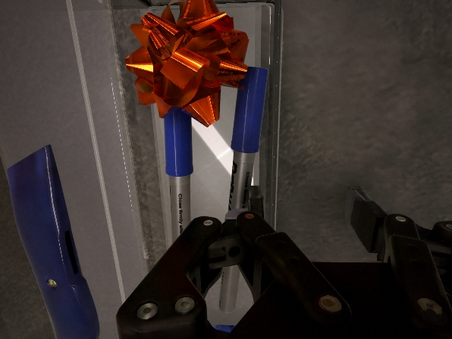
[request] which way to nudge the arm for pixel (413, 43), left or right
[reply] Right
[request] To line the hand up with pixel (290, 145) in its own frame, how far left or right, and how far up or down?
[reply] 0.7 cm left / 3.0 cm up
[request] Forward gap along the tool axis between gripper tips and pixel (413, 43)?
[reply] 1.2 cm
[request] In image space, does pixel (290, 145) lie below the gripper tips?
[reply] No
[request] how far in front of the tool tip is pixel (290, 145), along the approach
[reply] 1.6 cm
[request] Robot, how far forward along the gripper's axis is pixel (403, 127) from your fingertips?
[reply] 1.1 cm
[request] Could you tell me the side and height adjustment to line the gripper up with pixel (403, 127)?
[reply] 6.1 cm right / 4.4 cm up
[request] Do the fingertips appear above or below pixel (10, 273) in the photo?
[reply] Above
